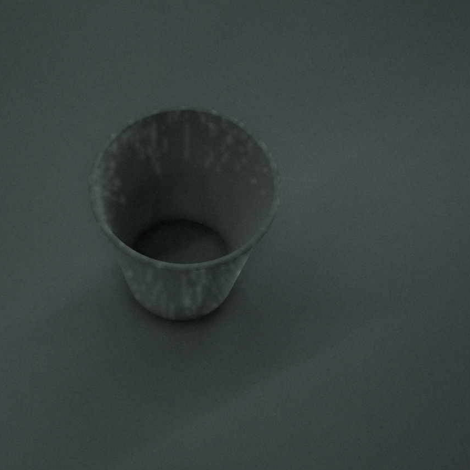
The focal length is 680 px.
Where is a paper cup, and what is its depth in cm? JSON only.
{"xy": [189, 202], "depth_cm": 32.9}
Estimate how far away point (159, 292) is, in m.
0.285
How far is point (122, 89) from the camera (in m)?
0.385
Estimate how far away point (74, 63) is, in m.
0.394
